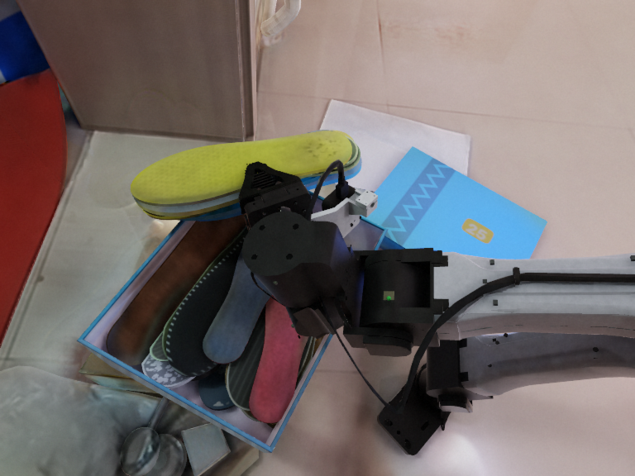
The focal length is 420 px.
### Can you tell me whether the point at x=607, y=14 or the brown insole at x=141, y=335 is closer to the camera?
brown insole at x=141, y=335

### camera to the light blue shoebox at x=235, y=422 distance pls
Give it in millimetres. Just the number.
501

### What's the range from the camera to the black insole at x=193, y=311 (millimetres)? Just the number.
501

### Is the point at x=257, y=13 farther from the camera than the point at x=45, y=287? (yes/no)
yes

